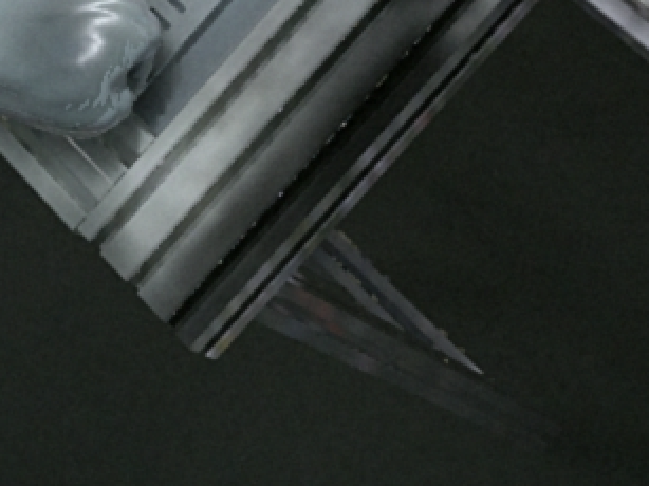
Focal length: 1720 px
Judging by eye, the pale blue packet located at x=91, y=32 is 81.1 cm from the camera.
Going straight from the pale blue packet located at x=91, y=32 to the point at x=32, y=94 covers 4.1 cm.
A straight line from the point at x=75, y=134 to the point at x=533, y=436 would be 75.3 cm long.
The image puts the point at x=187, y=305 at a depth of 81.2 cm.
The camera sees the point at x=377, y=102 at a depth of 80.1 cm.
